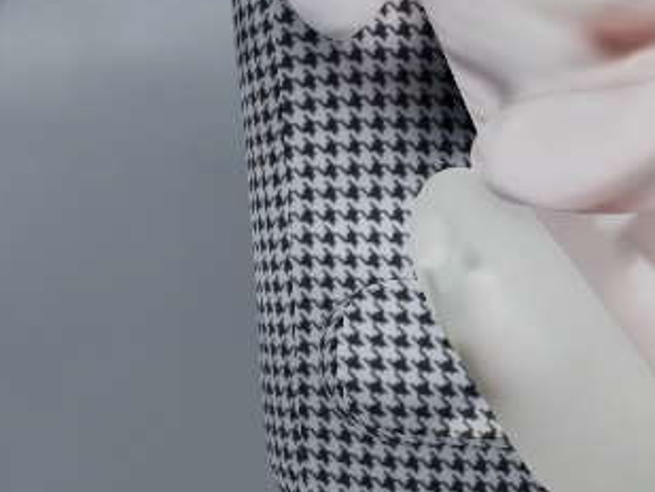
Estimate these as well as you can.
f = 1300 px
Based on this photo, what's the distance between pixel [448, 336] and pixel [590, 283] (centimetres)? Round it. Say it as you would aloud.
ten centimetres
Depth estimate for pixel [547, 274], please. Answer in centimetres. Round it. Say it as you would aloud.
seventy-nine centimetres
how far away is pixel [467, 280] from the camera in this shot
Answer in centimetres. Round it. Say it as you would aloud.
eighty-one centimetres
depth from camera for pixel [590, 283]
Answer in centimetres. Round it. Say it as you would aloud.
eighty-two centimetres
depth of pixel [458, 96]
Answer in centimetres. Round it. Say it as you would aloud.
ninety-one centimetres
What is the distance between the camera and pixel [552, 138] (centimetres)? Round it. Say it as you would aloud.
seventy-eight centimetres
